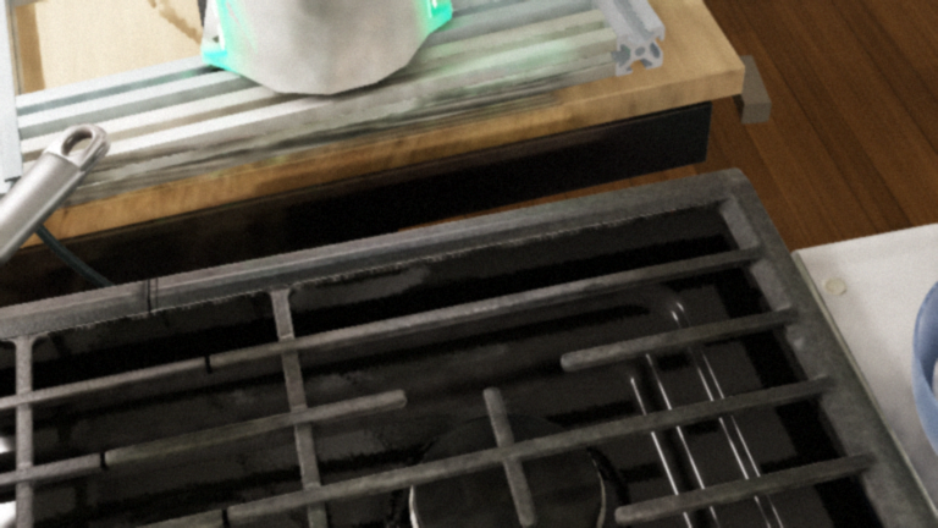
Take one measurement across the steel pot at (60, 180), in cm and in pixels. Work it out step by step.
Physical span ~ 2.6 cm
Opposite edges: (25, 173), (59, 205)
Apparent span = sqrt((59 - 25)**2 + (205 - 173)**2) = 47 px
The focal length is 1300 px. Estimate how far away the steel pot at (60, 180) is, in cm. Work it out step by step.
Distance from the camera = focal length * physical span / apparent span = 1300 * 2.6 / 47 = 71.9 cm
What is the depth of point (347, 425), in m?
0.77
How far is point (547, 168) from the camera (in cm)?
99.9
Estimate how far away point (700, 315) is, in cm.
78.9
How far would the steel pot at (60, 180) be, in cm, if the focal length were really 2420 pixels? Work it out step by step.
Distance from the camera = focal length * physical span / apparent span = 2420 * 2.6 / 47 = 133.9 cm
